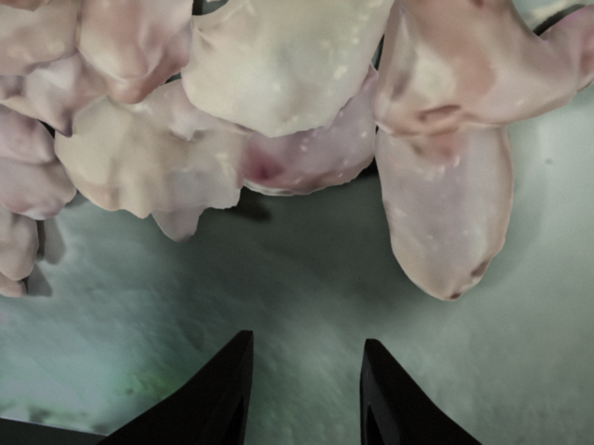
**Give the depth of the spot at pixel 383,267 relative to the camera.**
0.217 m

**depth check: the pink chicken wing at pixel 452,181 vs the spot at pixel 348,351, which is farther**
the spot at pixel 348,351

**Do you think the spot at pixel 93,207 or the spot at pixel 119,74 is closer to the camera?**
the spot at pixel 119,74

